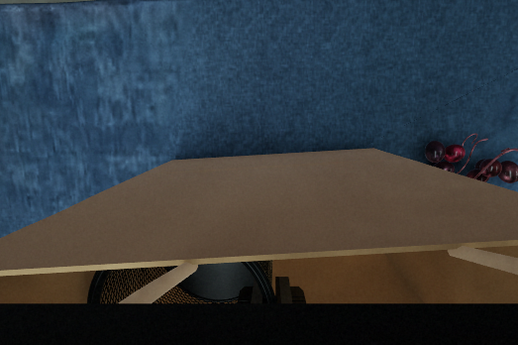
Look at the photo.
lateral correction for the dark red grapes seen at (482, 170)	Right.
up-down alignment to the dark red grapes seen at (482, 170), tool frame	Up: 2 inches.
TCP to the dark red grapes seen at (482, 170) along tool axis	6 inches.
